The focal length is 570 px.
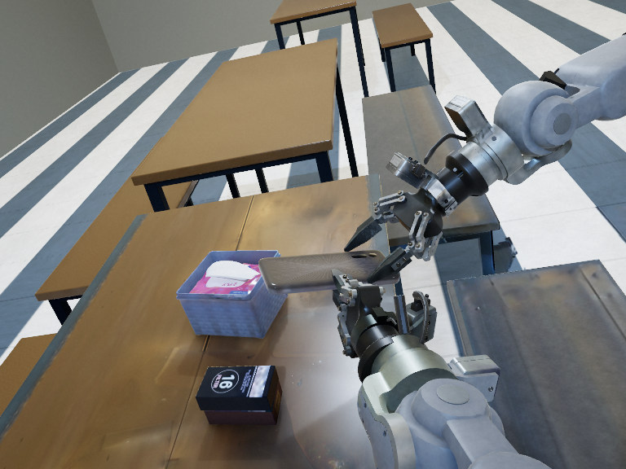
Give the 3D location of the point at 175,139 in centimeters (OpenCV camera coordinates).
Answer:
(-46.0, -31.8, 190.6)

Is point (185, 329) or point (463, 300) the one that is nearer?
point (185, 329)

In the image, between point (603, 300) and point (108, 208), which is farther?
point (108, 208)

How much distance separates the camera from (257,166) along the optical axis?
165.5 cm

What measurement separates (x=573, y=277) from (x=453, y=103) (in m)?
0.817

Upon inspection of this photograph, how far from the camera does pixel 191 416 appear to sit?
764mm

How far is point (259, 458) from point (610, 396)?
695 millimetres

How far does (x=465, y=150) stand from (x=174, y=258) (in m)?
0.670

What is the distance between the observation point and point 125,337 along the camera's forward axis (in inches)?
37.74

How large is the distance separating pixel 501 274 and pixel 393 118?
4.361 feet

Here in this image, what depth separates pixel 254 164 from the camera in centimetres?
165.1

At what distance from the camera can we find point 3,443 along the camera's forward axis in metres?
0.797

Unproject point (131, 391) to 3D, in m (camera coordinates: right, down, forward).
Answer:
(-0.266, 0.230, 0.835)

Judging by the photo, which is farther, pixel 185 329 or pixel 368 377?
pixel 185 329

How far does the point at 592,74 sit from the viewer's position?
717 mm

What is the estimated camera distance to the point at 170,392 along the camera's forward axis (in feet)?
2.675

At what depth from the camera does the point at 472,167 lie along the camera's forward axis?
27.92 inches
